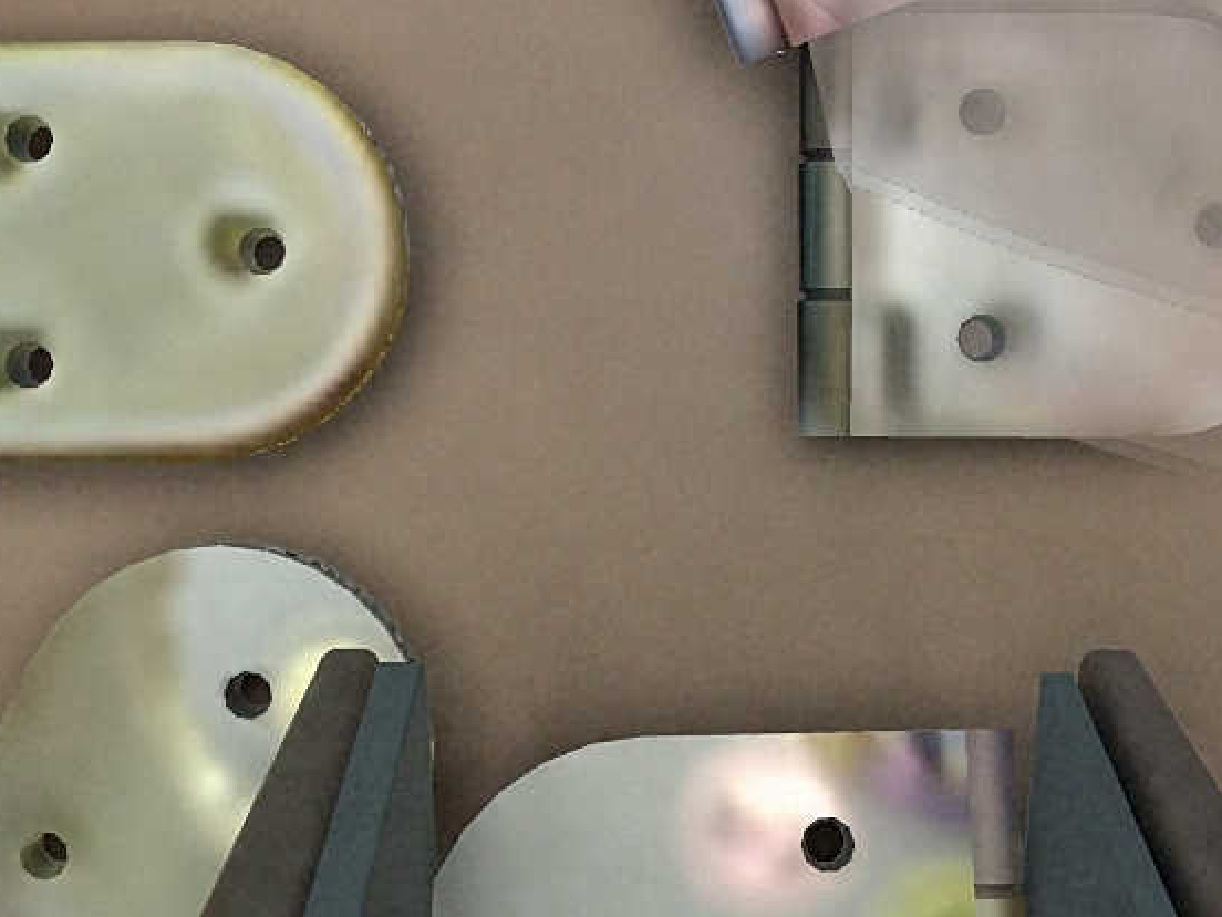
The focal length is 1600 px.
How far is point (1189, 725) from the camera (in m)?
0.129
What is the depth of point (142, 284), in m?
0.123
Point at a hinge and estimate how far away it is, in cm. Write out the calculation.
Position in the image: (151, 269)
Opposite edges: (181, 40), (181, 462)
Span in pixels = 462 - 40 = 422 px
True span ≈ 3.3 cm
Depth = focal length · true span / span in pixels = 1600 · 3.3 / 422 = 12.5 cm
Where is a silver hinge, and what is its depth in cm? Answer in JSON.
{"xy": [875, 262], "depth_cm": 12.3}
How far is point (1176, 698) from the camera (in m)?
0.129
